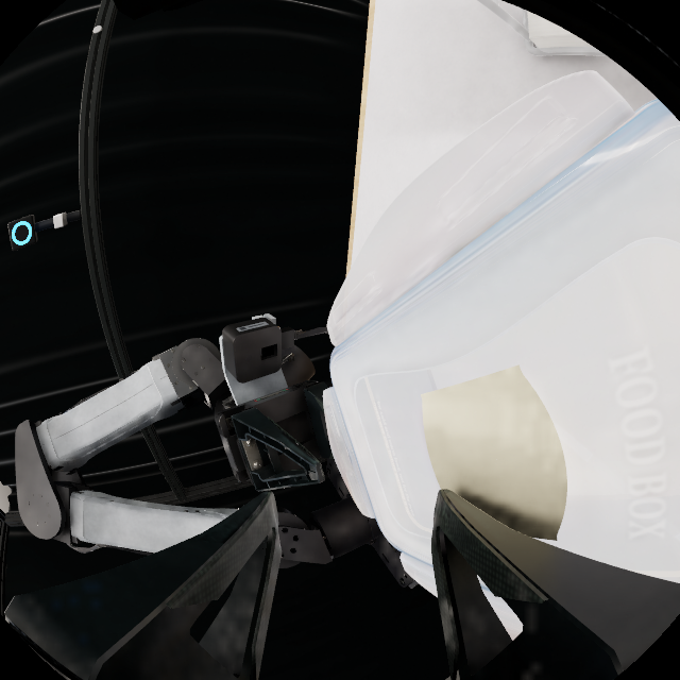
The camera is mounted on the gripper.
(1) Estimate the sideways and vertical offset of the spot at [458, 417] from the gripper's line of sight.
Solution: 3.1 centimeters right / 3.1 centimeters up.
(2) Estimate the sideways and vertical offset of the spot at [168, 544] from the gripper's line of sight.
Solution: 17.8 centimeters left / 17.5 centimeters down.
(3) In this wrist-cam shot, is the spot at [253, 440] right of the fingers? Yes or no?
Solution: No.
(4) With 26 centimeters more along my pointing direction, would I still be short of the spot at [253, 440]? Yes or no?
Solution: No.
(5) What's the forward offset of the spot at [168, 544] from the fingertips along the tool axis?
Solution: 9.1 centimeters.
